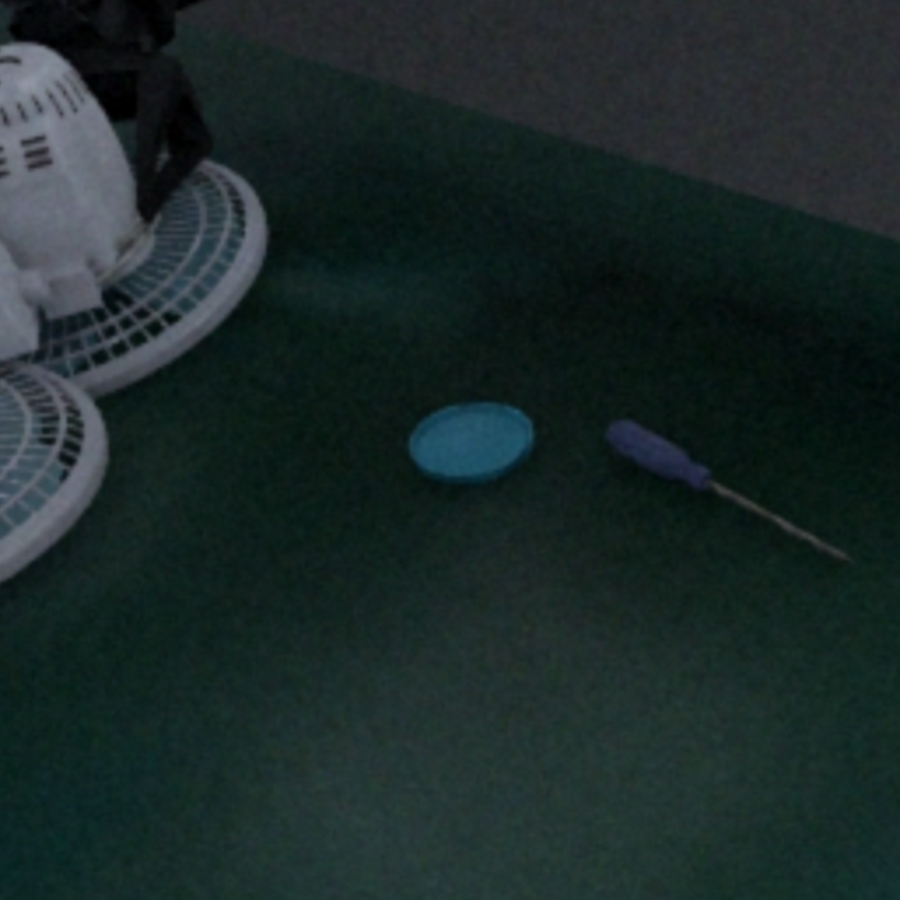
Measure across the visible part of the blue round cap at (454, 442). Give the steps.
Physical span ~ 5.9 cm
Edges: (409, 442), (532, 442)
Apparent span = 532 - 409 = 123 px
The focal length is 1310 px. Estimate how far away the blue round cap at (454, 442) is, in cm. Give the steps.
Distance from the camera = focal length * physical span / apparent span = 1310 * 5.9 / 123 = 62.8 cm
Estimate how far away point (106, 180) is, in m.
0.684
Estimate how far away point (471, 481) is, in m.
0.600
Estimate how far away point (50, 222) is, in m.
0.655
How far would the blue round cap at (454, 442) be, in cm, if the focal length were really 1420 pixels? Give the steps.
Distance from the camera = focal length * physical span / apparent span = 1420 * 5.9 / 123 = 68.1 cm
